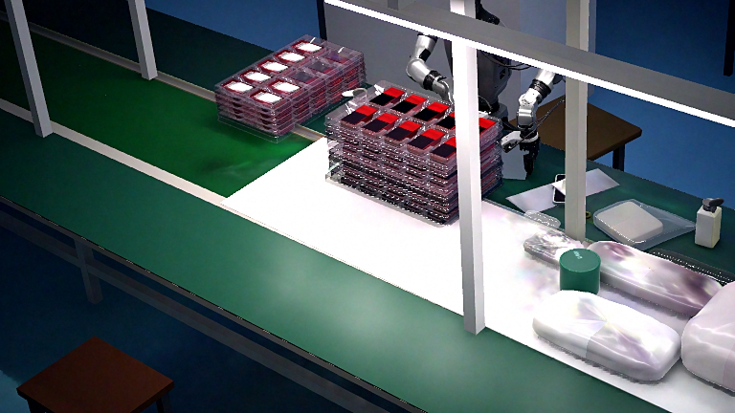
Q1. How much is the distance from the grey metal post near (577, 232) to the crinkled clear bag near (549, 249)?
A1. about 0.10 meters

Q2. Quick one: depth of point (60, 309)?
A2. about 5.07 meters

Q3. How far is the crinkled clear bag near (549, 249) from me, looking through this camera?
A3. about 3.83 meters

Q4. In this picture, how far from the camera is the white bag near (561, 324)?
A4. about 3.49 meters

Q5. Could you estimate how far the grey metal post near (577, 232) is from the camera?
A5. about 3.85 meters

Q6. How far is point (162, 392) from where the picture was taken?
A6. about 3.96 meters

